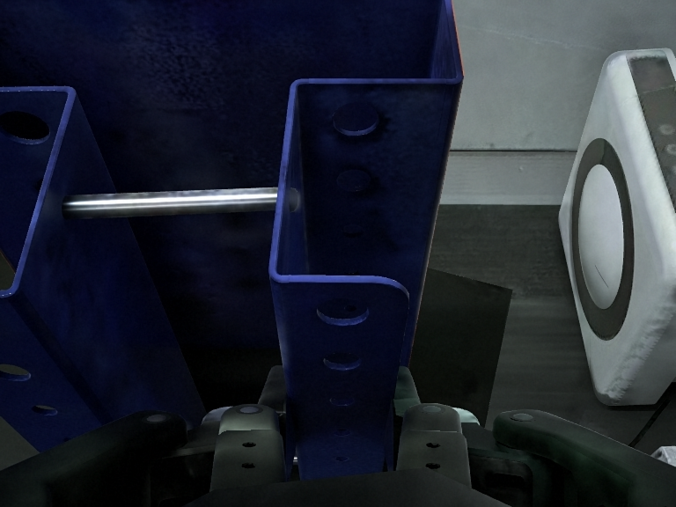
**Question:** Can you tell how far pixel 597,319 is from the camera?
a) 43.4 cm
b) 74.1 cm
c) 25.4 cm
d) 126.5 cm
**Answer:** d

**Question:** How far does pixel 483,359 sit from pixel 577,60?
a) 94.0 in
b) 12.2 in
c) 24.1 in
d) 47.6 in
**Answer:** d

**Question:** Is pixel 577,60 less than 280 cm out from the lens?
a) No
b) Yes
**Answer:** b

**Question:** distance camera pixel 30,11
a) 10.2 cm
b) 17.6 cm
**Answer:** b

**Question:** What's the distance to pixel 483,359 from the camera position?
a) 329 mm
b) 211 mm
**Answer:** a

